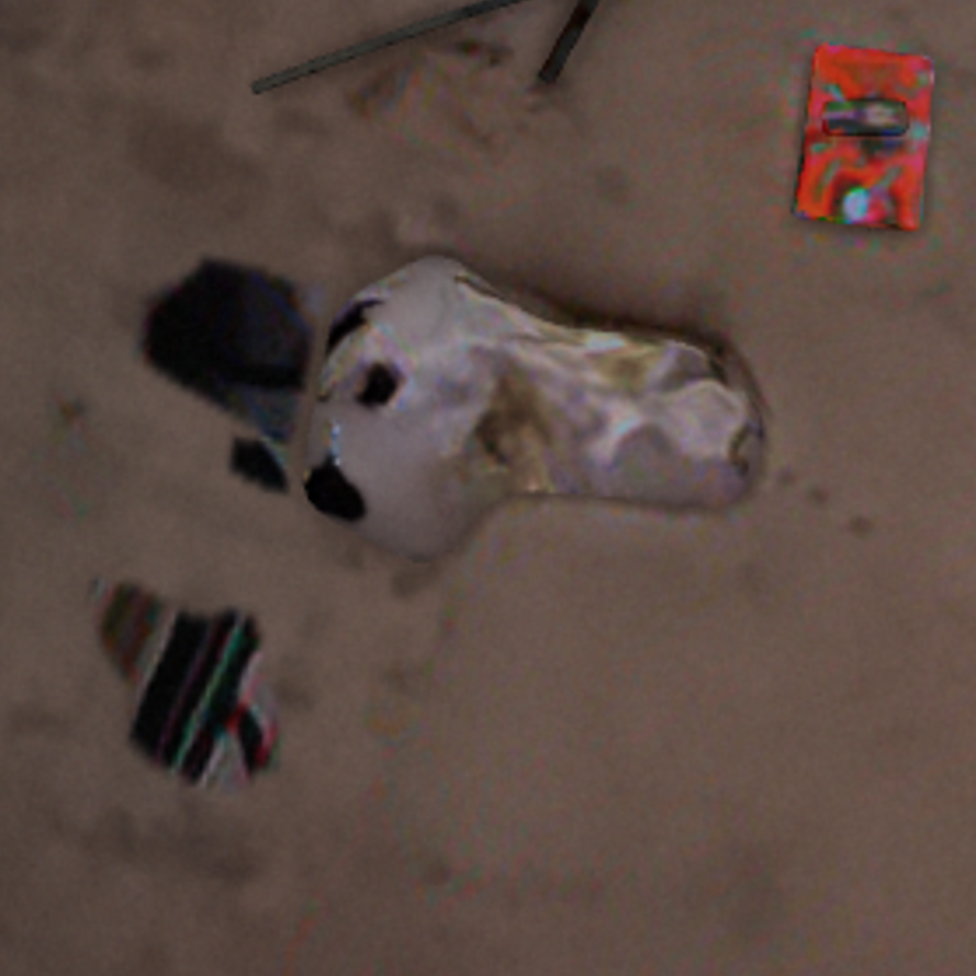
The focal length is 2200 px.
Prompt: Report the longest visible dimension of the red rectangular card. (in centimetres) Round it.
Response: 7cm

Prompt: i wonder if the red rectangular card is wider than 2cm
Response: Yes

